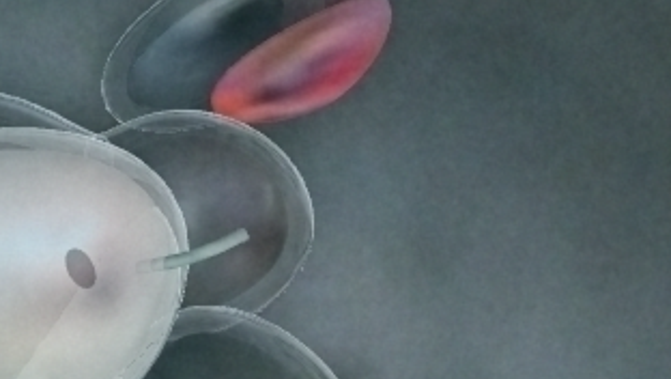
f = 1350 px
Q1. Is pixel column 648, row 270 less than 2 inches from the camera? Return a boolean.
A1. false

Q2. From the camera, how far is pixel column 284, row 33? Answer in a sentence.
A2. Pixel column 284, row 33 lies at roughly 3.8 inches from the camera.

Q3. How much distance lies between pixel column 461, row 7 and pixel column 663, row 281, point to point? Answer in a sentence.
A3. The distance of pixel column 461, row 7 from pixel column 663, row 281 is about 1.1 inches.

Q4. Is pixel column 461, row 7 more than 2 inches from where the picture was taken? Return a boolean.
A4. true

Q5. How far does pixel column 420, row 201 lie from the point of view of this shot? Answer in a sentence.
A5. Pixel column 420, row 201 is at a depth of 4.3 inches.

